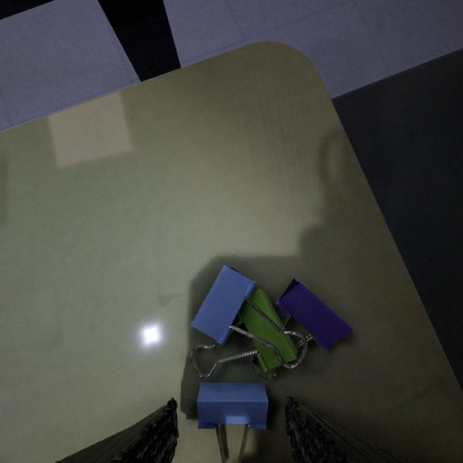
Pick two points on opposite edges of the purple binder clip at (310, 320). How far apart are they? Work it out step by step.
Actual size ≈ 3.3 cm
Edge pixels: (282, 295), (334, 342)
Size in pixels = √((334 - 282)² + (342 - 295)²) = 70 px
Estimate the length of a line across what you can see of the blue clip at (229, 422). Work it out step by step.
Actual size ≈ 3.2 cm
Edge pixels: (198, 422), (266, 422)
Size in pixels = 266 - 198 = 68 px
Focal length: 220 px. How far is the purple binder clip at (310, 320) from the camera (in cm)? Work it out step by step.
Distance from the camera = focal length × actual size / size in pixels = 220 × 3.3 / 70 = 10.4 cm
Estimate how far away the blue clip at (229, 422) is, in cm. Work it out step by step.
Distance from the camera = focal length × actual size / size in pixels = 220 × 3.2 / 68 = 10.4 cm
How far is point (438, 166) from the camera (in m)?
0.437
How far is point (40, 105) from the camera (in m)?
0.898
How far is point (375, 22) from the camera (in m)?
0.943
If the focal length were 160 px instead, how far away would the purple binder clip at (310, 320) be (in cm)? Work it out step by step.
Distance from the camera = focal length × actual size / size in pixels = 160 × 3.3 / 70 = 7.5 cm
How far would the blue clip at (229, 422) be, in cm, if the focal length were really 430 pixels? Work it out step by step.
Distance from the camera = focal length × actual size / size in pixels = 430 × 3.2 / 68 = 20.2 cm
